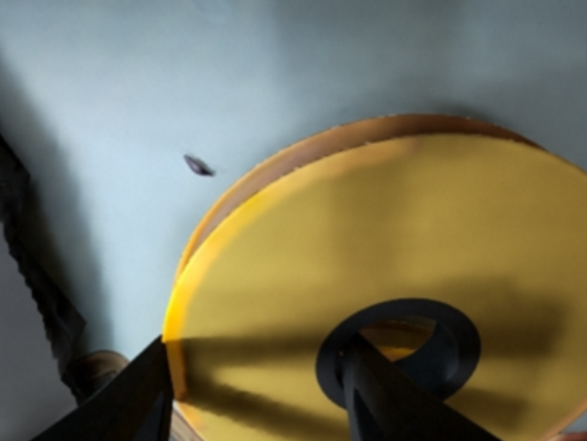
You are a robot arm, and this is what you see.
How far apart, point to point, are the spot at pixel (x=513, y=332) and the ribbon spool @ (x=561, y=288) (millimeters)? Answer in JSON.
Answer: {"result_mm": 15}
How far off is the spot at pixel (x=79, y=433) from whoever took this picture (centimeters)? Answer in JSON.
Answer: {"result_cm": 6.4}
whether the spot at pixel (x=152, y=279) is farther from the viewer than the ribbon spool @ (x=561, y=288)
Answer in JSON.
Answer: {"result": true}
